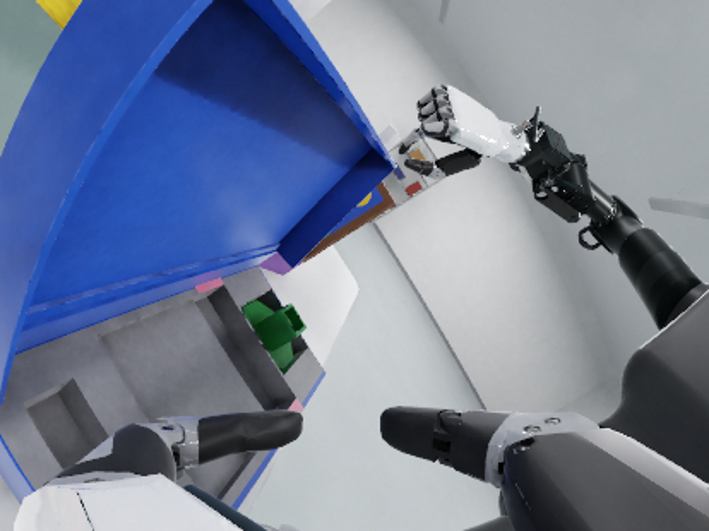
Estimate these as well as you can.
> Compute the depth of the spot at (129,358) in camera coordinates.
183 millimeters
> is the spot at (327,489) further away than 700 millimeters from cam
yes
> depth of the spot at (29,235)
57 millimeters
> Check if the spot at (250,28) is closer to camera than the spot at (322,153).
yes
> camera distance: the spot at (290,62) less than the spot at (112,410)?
yes
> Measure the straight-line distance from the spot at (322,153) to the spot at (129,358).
186 millimeters
